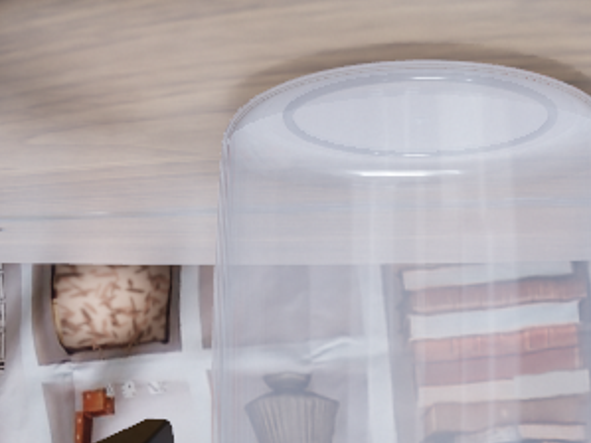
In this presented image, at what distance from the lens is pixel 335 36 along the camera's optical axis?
0.08 m

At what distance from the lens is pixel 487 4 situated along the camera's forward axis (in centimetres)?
6.8

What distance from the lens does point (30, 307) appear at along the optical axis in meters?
0.59

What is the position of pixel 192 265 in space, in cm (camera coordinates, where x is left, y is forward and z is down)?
(8.6, 53.2, 3.7)

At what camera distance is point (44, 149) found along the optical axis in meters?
0.14

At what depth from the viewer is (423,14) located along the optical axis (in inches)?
2.81

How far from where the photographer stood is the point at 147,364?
53.0cm

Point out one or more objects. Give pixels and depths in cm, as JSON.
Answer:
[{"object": "clear measuring cup", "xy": [382, 317], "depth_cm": 7.4}]

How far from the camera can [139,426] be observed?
0.10 metres

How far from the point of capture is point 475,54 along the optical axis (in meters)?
0.08

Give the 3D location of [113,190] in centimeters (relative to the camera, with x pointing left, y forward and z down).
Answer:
(5.6, 19.2, -0.9)
